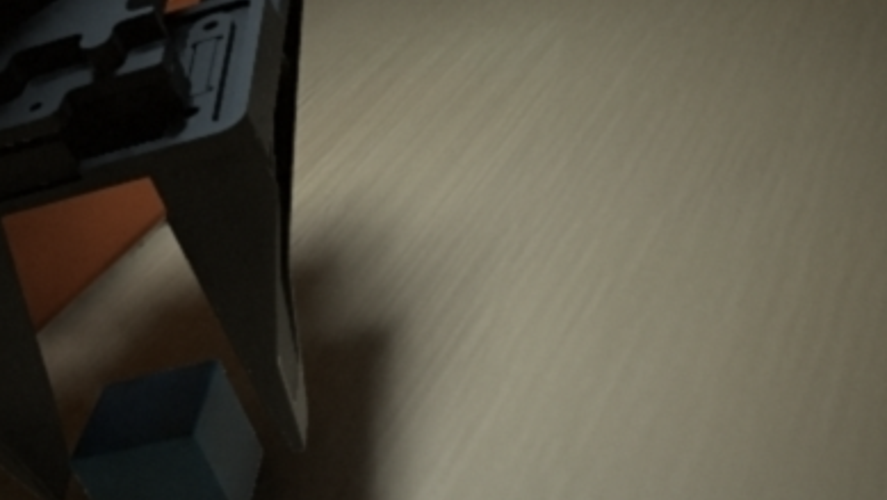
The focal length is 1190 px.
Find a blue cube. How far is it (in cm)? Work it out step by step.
Position in the image: (197, 460)
Edges: (80, 479), (256, 438)
Span in pixels = √((256 - 80)² + (479 - 438)²) = 181 px
Physical span ≈ 4.3 cm
Distance = focal length · physical span / span in pixels = 1190 · 4.3 / 181 = 28.3 cm
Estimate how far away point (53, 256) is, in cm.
38.5
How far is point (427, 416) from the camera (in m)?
0.287
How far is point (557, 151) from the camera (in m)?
0.390
